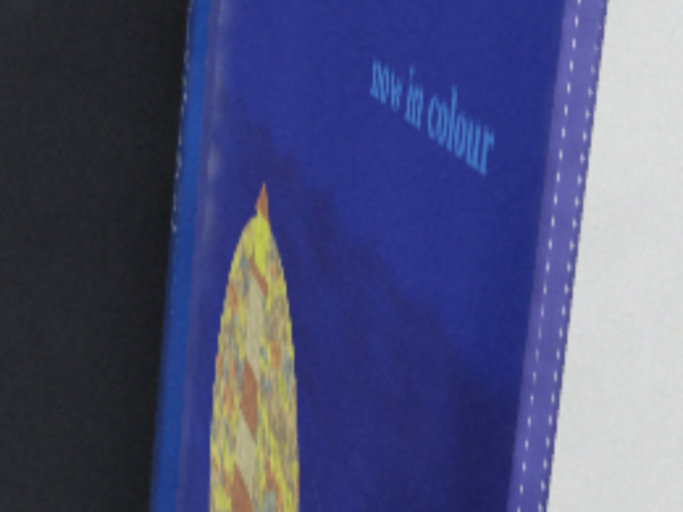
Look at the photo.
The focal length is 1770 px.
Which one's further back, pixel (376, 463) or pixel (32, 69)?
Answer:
Pixel (32, 69), I'd say.
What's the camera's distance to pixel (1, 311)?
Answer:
It's about 33.8 centimetres away.
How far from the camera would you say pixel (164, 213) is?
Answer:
Approximately 33.9 centimetres.
